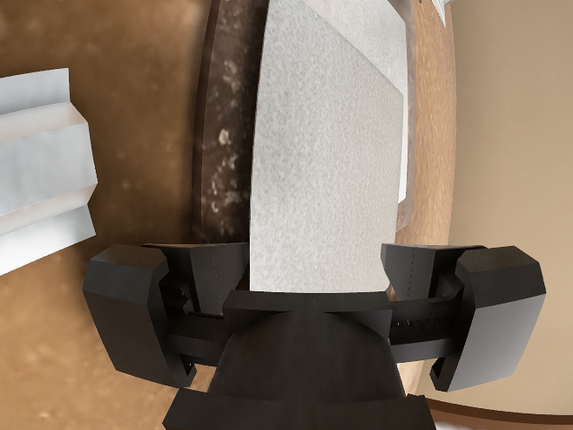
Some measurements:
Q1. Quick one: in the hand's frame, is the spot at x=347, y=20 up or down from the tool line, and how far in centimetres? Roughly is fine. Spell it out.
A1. nineteen centimetres up

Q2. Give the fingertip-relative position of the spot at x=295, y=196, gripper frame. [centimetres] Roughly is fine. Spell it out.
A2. one centimetre left, then three centimetres up, then two centimetres forward

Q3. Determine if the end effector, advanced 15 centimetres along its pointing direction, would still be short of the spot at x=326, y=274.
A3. no

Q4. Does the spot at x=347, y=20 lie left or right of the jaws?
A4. right

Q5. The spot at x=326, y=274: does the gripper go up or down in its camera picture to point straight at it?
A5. down

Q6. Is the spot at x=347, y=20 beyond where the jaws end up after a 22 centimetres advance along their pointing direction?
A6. no

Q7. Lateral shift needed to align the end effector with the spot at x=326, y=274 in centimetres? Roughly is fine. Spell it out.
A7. one centimetre right

